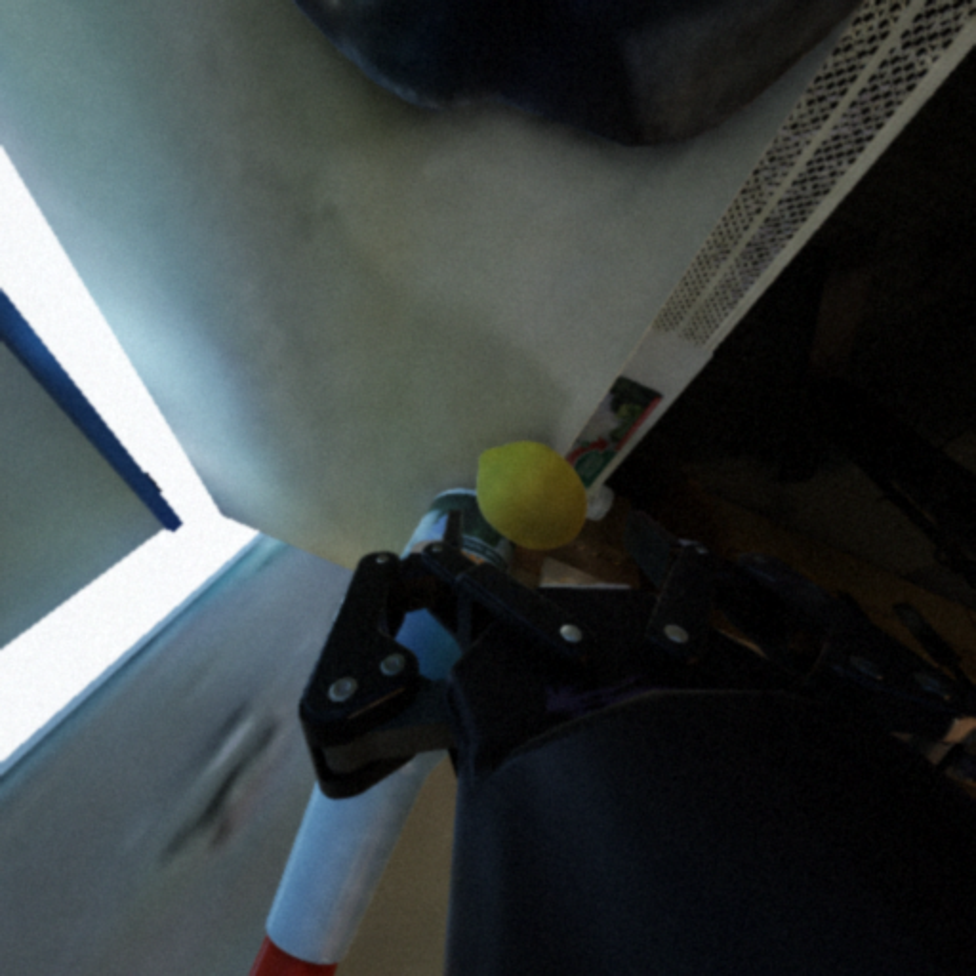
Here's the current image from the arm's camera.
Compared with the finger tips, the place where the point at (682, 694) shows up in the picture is lower.
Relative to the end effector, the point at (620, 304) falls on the right.
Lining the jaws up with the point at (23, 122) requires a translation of 27.9 centimetres to the left and 20.2 centimetres up.
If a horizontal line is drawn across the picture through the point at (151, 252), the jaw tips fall below it.
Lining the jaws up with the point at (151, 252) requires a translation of 24.5 centimetres to the left and 14.8 centimetres up.
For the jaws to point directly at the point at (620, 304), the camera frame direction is up.
